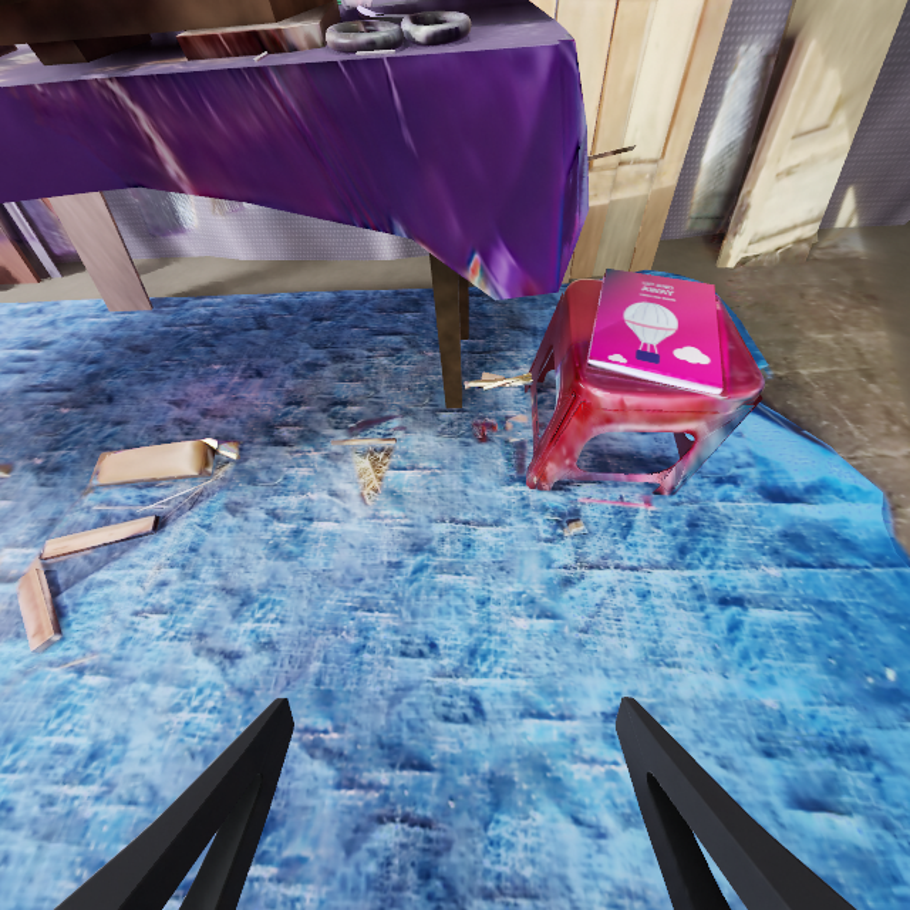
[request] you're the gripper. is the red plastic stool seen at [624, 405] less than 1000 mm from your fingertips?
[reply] Yes.
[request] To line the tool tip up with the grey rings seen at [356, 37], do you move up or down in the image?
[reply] up
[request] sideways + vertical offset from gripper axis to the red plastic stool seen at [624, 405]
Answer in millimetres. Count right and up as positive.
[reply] [+235, +31]
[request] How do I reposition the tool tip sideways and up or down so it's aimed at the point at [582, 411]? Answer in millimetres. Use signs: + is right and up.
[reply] [+184, +20]
